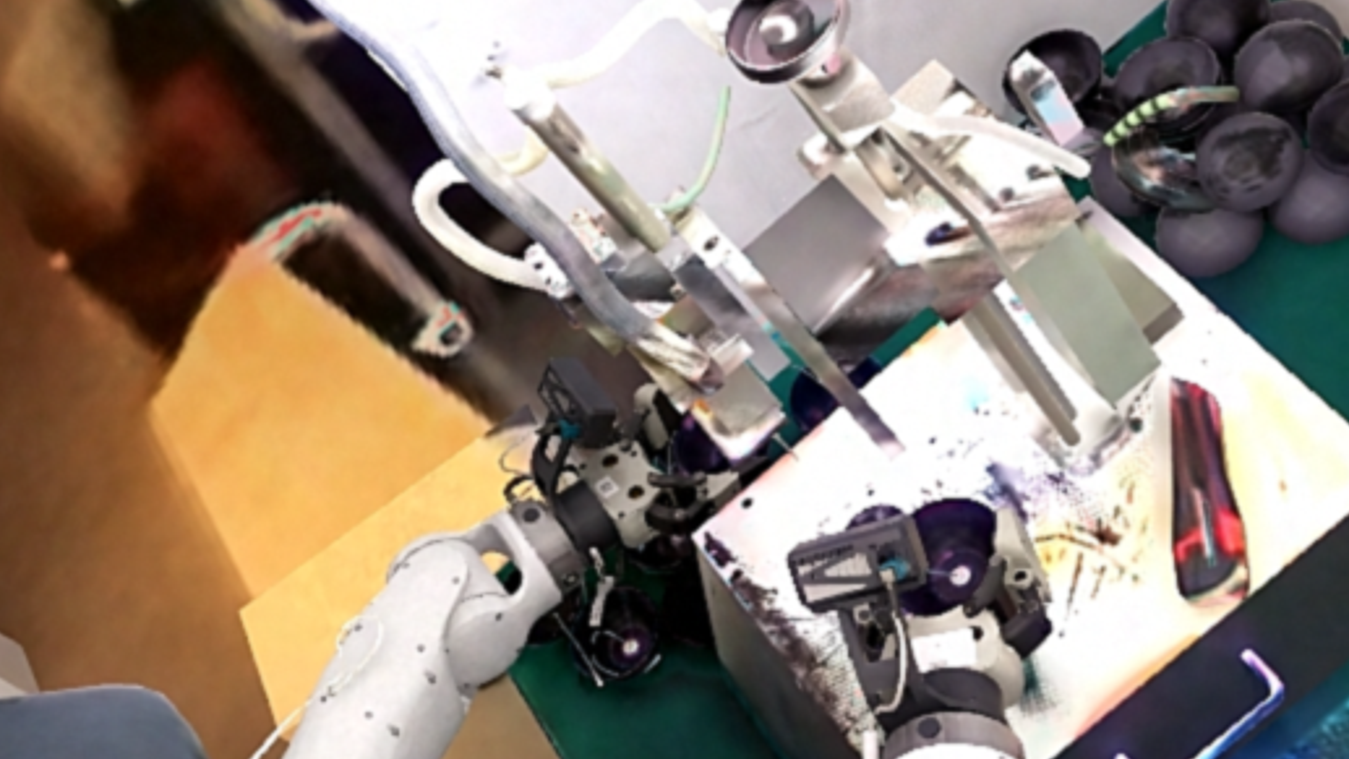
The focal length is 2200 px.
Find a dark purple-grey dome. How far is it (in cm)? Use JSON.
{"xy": [1256, 155], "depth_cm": 154.5}
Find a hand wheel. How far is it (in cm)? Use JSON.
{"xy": [771, 45], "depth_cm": 107.3}
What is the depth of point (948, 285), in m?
1.183
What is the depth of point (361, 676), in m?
1.530
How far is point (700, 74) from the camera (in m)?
1.603
